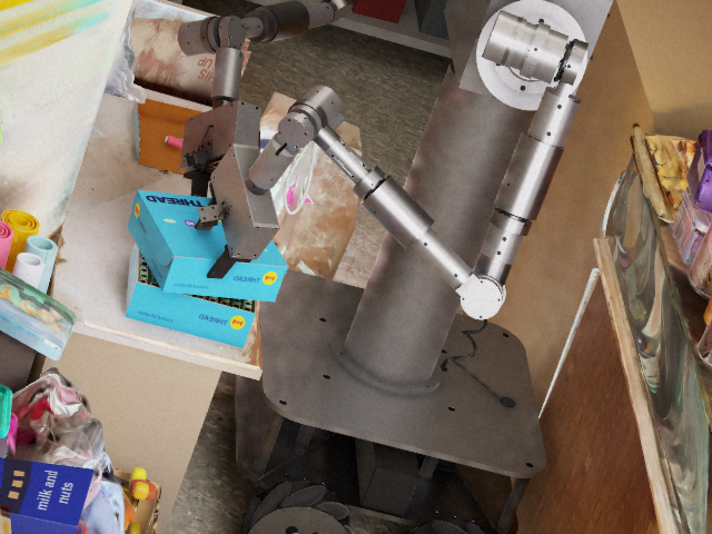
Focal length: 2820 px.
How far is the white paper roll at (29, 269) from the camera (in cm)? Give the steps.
Physical size ~ 4.2 cm
Endpoints: (14, 265), (42, 273)
Size in pixels = sqrt((42 - 14)**2 + (273 - 265)**2) = 29 px
Distance = focal length * physical size / size in pixels = 2820 * 4.2 / 29 = 408.4 cm
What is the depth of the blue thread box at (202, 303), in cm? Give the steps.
Physical size ~ 20.6 cm
Endpoints: (128, 278), (252, 320)
Size in pixels = sqrt((252 - 128)**2 + (320 - 278)**2) = 131 px
Distance = focal length * physical size / size in pixels = 2820 * 20.6 / 131 = 443.5 cm
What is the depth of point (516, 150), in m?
4.058
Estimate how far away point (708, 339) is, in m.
3.950
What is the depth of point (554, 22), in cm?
422.1
